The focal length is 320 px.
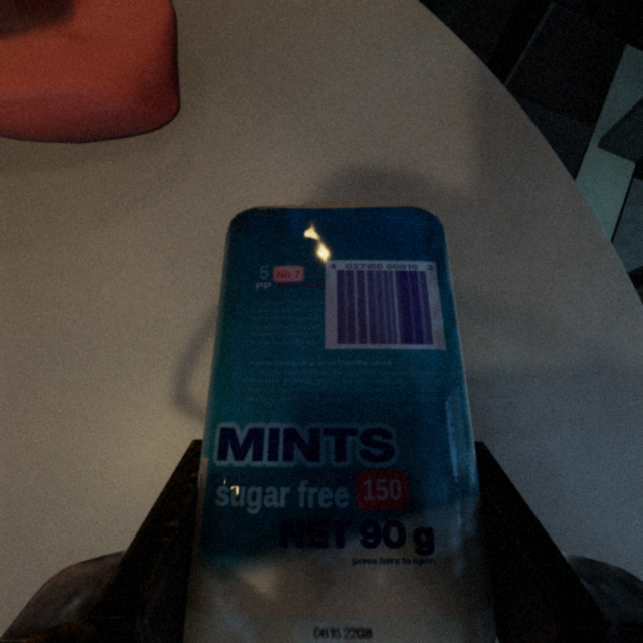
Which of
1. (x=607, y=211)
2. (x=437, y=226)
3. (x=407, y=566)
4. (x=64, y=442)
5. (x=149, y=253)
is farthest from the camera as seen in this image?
(x=607, y=211)

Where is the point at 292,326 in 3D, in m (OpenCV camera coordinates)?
(-0.006, 0.001, 0.068)

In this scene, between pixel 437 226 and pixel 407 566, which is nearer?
pixel 407 566

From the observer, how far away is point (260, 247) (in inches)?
2.91

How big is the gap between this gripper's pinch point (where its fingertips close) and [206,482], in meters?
0.036

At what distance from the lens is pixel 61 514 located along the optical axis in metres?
0.122

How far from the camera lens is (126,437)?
0.426 ft

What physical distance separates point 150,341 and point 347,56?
0.620 feet

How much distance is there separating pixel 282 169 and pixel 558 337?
0.507ft

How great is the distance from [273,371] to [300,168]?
0.436 ft

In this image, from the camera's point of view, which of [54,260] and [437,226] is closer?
[437,226]

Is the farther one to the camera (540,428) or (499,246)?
(499,246)

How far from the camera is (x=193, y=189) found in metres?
0.159

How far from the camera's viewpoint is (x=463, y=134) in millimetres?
173

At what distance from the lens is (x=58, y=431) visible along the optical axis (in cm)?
13.0

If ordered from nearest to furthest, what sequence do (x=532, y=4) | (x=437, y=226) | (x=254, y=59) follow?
(x=437, y=226) → (x=254, y=59) → (x=532, y=4)

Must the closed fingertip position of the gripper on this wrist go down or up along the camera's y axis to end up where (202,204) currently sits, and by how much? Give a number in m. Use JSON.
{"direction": "up", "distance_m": 0.094}

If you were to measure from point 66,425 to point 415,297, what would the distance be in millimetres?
146

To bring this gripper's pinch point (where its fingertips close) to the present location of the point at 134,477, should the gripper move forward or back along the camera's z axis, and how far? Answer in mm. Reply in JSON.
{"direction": "forward", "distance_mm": 41}

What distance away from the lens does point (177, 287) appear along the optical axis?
0.146 m

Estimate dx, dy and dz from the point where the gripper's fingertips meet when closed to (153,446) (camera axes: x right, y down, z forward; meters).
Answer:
(-0.072, 0.014, 0.044)

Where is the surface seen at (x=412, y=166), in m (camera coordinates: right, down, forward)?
(0.047, -0.081, 0.166)

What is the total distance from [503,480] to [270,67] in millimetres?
219

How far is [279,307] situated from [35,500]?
135 millimetres

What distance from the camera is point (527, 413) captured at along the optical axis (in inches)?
5.40

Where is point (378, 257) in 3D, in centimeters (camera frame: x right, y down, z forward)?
(1.3, -1.5, 7.3)

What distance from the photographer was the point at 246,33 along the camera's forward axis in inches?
7.31
